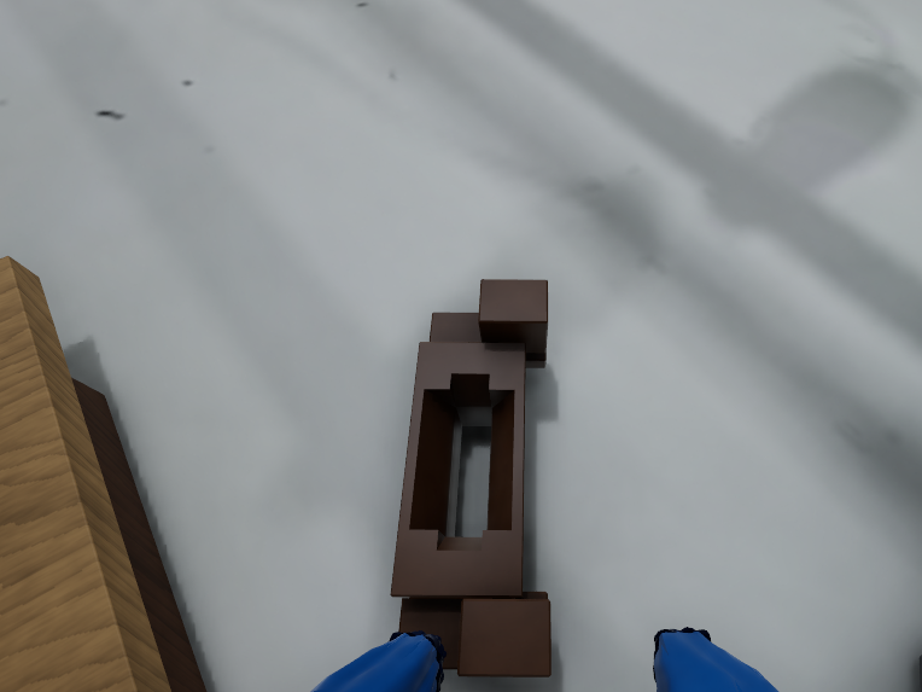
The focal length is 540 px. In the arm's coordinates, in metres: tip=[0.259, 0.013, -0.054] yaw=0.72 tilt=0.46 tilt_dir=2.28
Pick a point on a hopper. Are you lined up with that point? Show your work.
Hopper: pixel (450, 587)
Spot straight below the gripper: (535, 651)
Offset right in the picture ≈ -0.016 m
Offset up in the picture ≈ 0.012 m
Picture right, in the arm's axes = (cos(yaw), sin(yaw)) = (cos(0.72), sin(0.72)) = (0.752, 0.659)
Picture up, in the arm's axes = (-sin(yaw), cos(yaw)) = (-0.659, 0.752)
Move = offset right × picture right + offset up × picture up = -0.016 × (0.752, 0.659) + 0.012 × (-0.659, 0.752) = (-0.020, -0.002) m
New position = tip + move = (0.259, 0.013) + (-0.020, -0.002) = (0.239, 0.011) m
Length of the move = √((-0.020)² + (-0.002)²) = 0.02010 m
Lined up (within 0.02 m)? 0.02010 ≥ 0.02, so no
